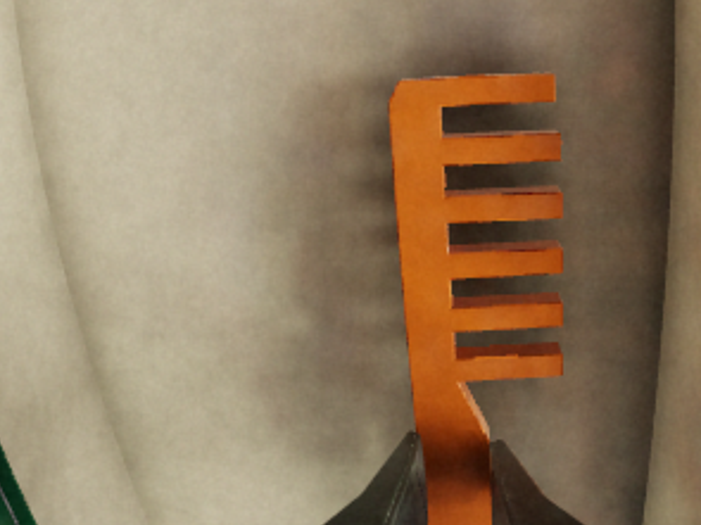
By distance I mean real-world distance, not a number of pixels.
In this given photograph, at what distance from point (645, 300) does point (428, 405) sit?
0.055 meters

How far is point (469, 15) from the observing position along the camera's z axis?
13.3 centimetres

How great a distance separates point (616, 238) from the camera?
0.475ft

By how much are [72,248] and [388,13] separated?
89 mm

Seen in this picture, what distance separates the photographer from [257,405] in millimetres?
171

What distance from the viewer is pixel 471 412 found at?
0.137 meters

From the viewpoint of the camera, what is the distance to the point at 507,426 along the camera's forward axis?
0.165 m

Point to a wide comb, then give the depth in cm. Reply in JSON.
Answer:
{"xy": [445, 378], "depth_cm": 13.6}

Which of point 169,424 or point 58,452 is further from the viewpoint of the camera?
point 169,424

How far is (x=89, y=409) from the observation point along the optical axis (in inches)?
6.66

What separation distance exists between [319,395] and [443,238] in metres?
0.059

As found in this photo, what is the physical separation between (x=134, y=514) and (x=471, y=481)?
0.324 ft

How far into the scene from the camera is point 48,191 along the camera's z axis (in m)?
0.158

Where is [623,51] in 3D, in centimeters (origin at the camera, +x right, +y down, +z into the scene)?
(5.3, -4.4, 13.1)

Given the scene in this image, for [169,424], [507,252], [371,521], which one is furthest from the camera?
[169,424]

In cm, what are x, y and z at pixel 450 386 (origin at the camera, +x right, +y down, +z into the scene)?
(1.9, 2.4, 13.6)

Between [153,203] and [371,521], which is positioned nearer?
[371,521]

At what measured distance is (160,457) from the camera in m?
0.181
